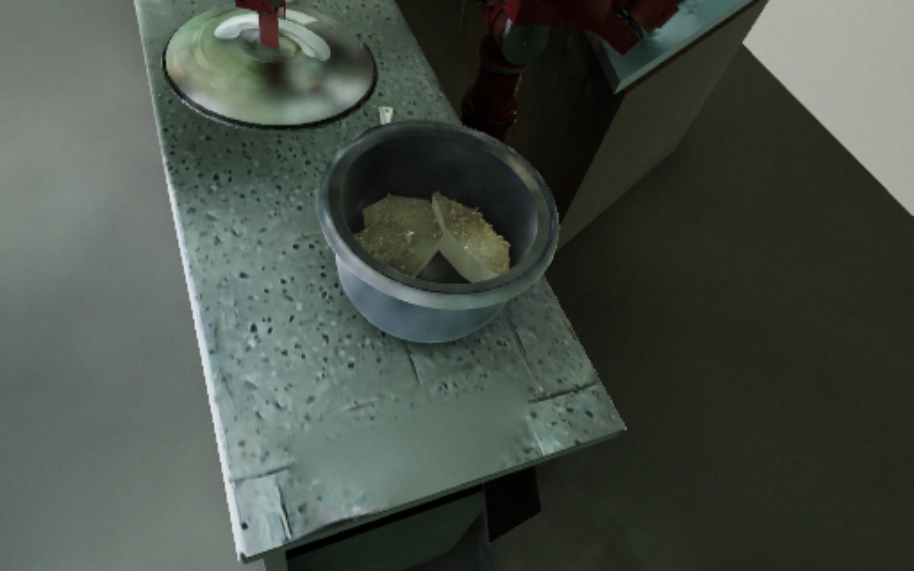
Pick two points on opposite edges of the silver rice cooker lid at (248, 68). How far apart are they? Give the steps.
Actual size ≈ 28.0 cm
Edges: (162, 68), (378, 68)
Size in pixels = 378 − 162 = 216 px
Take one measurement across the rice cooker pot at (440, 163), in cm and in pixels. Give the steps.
Actual size ≈ 30.5 cm
Edges: (346, 293), (512, 149)
Size in pixels = √((512 − 346)² + (293 − 149)²) = 220 px
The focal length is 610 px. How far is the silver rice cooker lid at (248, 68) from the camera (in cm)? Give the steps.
Distance = focal length × actual size / size in pixels = 610 × 28.0 / 216 = 79.1 cm
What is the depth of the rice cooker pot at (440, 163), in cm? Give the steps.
Distance = focal length × actual size / size in pixels = 610 × 30.5 / 220 = 84.6 cm
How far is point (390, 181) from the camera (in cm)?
89.1
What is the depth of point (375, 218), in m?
0.865
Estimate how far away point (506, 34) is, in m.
1.293
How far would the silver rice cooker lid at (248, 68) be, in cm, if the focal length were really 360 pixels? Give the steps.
Distance = focal length × actual size / size in pixels = 360 × 28.0 / 216 = 46.7 cm
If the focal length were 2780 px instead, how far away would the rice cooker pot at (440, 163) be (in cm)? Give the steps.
Distance = focal length × actual size / size in pixels = 2780 × 30.5 / 220 = 385.4 cm
